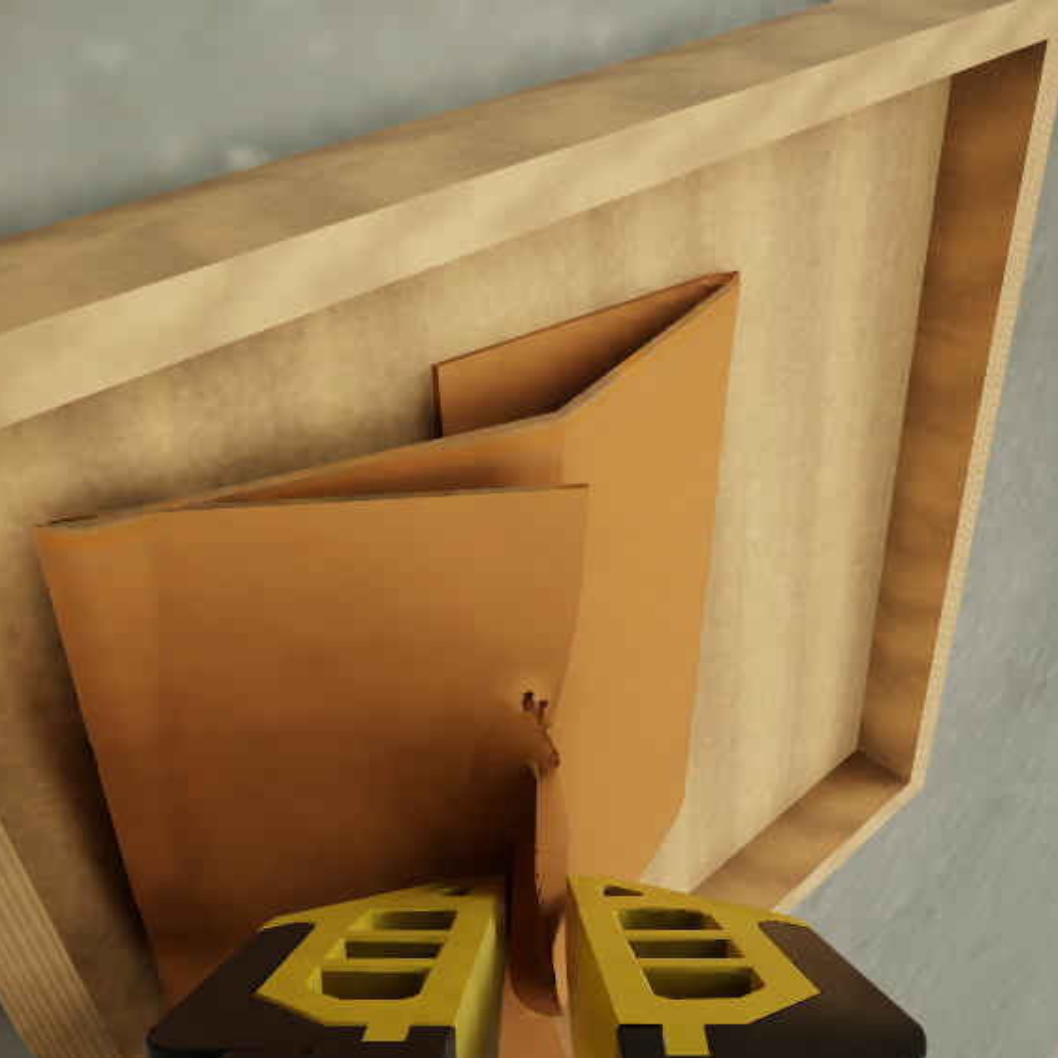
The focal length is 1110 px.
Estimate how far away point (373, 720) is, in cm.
13.5
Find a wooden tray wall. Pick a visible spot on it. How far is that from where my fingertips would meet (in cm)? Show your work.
Where the fingertips would meet: pixel (535, 914), depth: about 15.6 cm
Wooden tray wall: pixel (1025, 98), depth: about 19.8 cm
Forward = object depth - fingertip depth = 19.8 - 15.6 = 4.2 cm
Right of the fingertips: about 8.7 cm
Down from the fingertips: about -13.1 cm
Straight-line distance = sqrt(forward^2 + right^2 + down^2) = sqrt(4.2^2 + 8.7^2 + (-13.1)^2) = 16.3 cm
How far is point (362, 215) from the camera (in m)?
0.114
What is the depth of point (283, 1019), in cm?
9.4
